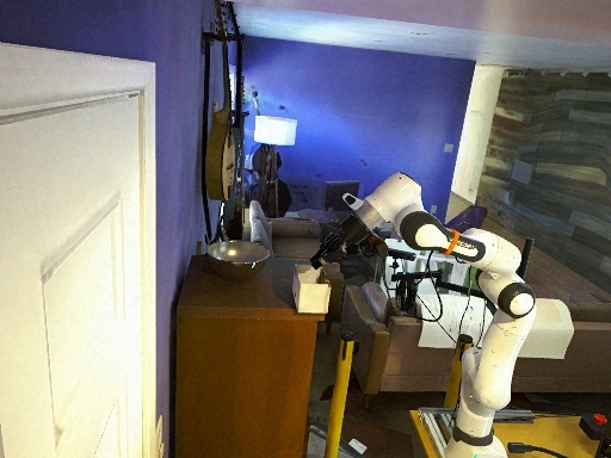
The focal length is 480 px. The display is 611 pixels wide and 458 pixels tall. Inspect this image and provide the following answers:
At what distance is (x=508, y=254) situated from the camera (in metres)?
1.344

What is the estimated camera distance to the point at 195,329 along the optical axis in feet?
4.257

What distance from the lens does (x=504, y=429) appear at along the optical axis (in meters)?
1.877

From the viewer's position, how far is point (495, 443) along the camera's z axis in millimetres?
1609

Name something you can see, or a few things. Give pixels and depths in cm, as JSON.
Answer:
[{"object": "barrier post", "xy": [343, 378], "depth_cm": 213.1}, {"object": "open box", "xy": [308, 291], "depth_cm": 127.7}, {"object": "silver bowl", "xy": [245, 252], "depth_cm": 157.5}]

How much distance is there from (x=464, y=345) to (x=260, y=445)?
3.678ft

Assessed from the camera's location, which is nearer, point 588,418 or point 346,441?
point 588,418

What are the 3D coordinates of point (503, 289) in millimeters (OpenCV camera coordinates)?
(565, 172, 1363)

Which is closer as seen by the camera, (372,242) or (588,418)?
(372,242)

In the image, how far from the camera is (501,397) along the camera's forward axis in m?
1.430

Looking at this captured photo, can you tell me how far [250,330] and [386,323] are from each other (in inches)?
75.45

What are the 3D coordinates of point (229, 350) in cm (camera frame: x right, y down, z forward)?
(-21.1, 33.8, 132.9)

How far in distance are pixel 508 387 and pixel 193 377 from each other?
0.942m

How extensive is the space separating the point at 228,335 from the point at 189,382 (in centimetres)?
18.4

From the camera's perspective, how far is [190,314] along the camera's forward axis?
1.281 m

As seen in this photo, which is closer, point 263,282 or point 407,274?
point 263,282

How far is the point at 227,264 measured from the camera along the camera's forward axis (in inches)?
55.12

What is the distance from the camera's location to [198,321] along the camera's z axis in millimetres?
1291
